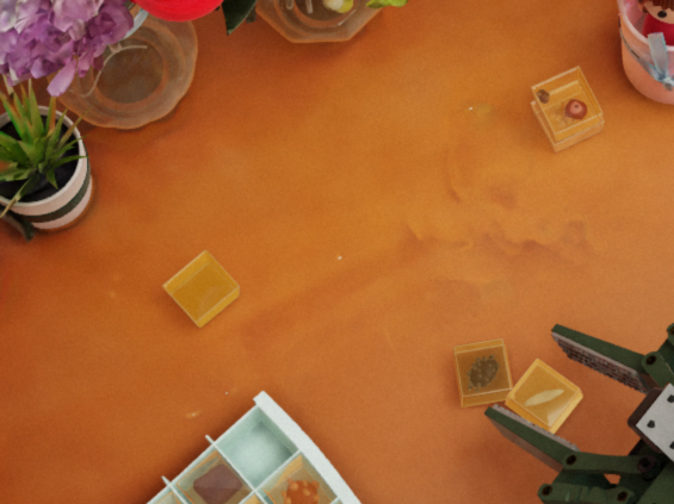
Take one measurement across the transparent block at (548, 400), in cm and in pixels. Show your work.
Actual size ≈ 3.4 cm
Edges: (519, 378), (568, 415)
Size in pixels = √((568 − 519)² + (415 − 378)²) = 61 px
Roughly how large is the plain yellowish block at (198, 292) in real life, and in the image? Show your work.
Actual size ≈ 3.2 cm
Edges: (180, 308), (225, 270)
Size in pixels = √((225 − 180)² + (308 − 270)²) = 59 px
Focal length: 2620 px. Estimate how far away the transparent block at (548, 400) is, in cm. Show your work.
Distance = focal length × actual size ÷ size in pixels = 2620 × 3.4 ÷ 61 = 146.0 cm
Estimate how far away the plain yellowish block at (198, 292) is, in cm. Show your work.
Distance = focal length × actual size ÷ size in pixels = 2620 × 3.2 ÷ 59 = 142.1 cm
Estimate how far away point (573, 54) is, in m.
1.481
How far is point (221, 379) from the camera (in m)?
1.431
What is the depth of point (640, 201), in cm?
145.0
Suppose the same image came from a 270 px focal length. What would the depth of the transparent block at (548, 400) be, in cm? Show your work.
Distance = focal length × actual size ÷ size in pixels = 270 × 3.4 ÷ 61 = 15.0 cm
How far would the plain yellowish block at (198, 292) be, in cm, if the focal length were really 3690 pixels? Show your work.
Distance = focal length × actual size ÷ size in pixels = 3690 × 3.2 ÷ 59 = 200.1 cm
